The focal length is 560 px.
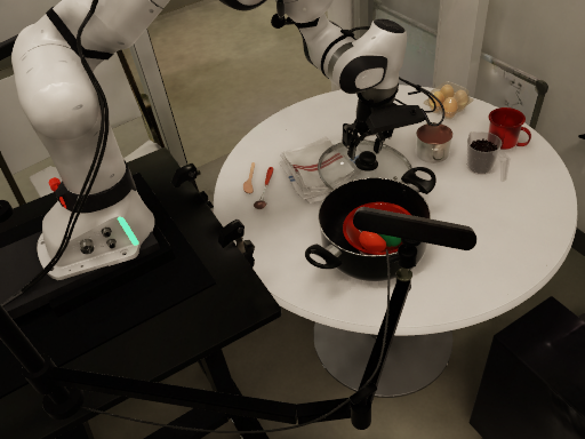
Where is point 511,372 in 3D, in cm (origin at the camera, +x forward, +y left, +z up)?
(137.0, -53.7, -37.5)

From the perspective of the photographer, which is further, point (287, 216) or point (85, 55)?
point (287, 216)

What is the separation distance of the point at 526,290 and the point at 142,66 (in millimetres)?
1640

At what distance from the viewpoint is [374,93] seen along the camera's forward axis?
1227 mm

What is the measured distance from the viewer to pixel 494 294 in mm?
1167

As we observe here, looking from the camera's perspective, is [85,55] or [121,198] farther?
[121,198]

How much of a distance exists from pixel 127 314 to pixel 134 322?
24mm

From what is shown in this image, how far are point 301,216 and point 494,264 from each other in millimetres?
463

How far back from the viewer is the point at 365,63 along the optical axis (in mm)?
1123

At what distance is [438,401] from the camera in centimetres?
176.6

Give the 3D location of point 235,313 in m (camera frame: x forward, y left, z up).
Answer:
(0.990, 0.100, -0.167)

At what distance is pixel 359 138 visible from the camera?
1335 millimetres

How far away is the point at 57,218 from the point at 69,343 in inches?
8.72

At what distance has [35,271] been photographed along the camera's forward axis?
3.395 feet

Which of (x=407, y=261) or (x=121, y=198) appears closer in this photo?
(x=407, y=261)

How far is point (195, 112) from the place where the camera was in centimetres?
305.5

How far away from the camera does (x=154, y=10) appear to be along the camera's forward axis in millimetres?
823
